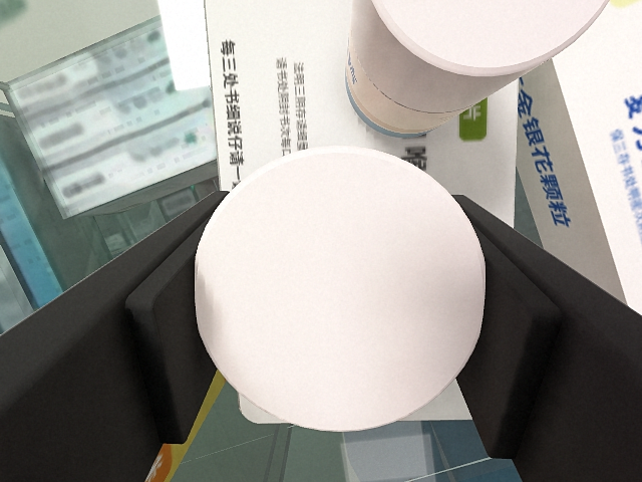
1. distance from camera to the pill bottle located at [398, 118]? No need to be exact.
Roughly 0.09 metres
2. I want to know how far the pill bottle located at [398, 118] is from the spot at pixel [255, 142]. No need to be exact.
Roughly 0.05 metres
3. Which is nearer to us in this shot, the spot at pixel [580, 263] or the spot at pixel [248, 68]?
The spot at pixel [248, 68]
4. how far is the spot at pixel [580, 263] from the spot at pixel [534, 174] in real life
No need to be exact.
Roughly 0.04 metres
5. Tell me which of the spot at pixel [361, 321] and the spot at pixel [534, 174] sits nearer to the lens.
The spot at pixel [361, 321]
6. How far off is the spot at pixel [255, 142] from whoever took this picture? No need to be exact.
Roughly 0.12 metres
7. How far is the spot at pixel [144, 433] from where the picture was taken? No need to be exact.
Roughly 0.04 metres
